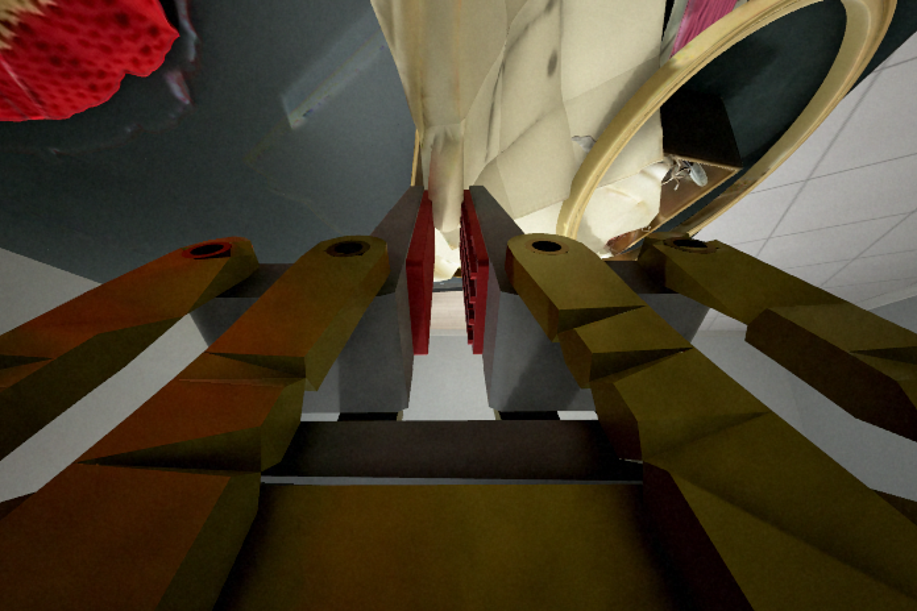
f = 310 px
Question: How far must I push the gripper forward so the fingertips line up with the wooden embroidery hoop @ x=750, y=20?
(A) 150 mm
(B) 39 mm
(C) 20 mm
(D) 77 mm
Answer: (B)

Question: Tell me the sideways distance I'd have to cover to line up with the wooden embroidery hoop @ x=750, y=20.
(A) left: 101 mm
(B) right: 101 mm
Answer: (B)

